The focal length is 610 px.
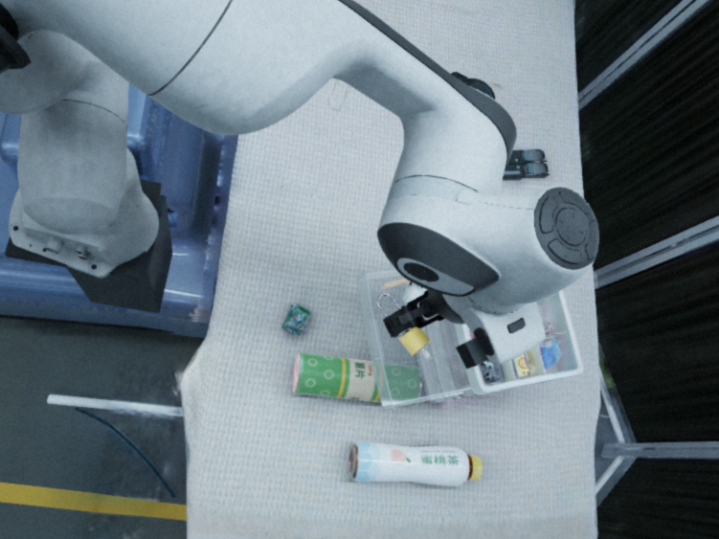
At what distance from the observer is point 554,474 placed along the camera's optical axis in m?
1.09

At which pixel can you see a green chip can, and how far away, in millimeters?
[346,370], 981 millimeters

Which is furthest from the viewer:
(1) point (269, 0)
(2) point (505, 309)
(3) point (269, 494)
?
(3) point (269, 494)

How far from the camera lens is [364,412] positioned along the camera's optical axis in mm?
1036

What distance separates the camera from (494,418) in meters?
1.09

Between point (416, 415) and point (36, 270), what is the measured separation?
0.85m

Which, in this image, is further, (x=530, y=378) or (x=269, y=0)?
(x=530, y=378)

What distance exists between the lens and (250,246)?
1062 millimetres

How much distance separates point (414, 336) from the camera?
3.081ft

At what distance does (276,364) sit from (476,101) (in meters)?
0.62

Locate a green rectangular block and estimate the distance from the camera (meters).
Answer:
(297, 314), 1.027 meters

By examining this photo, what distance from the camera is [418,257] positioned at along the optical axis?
0.51 metres

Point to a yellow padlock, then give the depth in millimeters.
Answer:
(408,340), 936 millimeters

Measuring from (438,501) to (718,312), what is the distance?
0.92m

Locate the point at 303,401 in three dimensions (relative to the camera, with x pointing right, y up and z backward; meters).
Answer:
(-0.093, -0.220, -1.014)

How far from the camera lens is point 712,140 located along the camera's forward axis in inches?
57.20

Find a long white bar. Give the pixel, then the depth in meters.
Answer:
[152,408], 1.610 meters

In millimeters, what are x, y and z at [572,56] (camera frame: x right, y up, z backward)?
(485, 485, -1382)

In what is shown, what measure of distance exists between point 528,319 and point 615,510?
4.206 feet

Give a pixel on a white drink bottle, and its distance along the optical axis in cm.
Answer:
(446, 465), 98.5 cm

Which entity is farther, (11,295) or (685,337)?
(685,337)

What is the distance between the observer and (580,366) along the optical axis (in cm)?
88.9
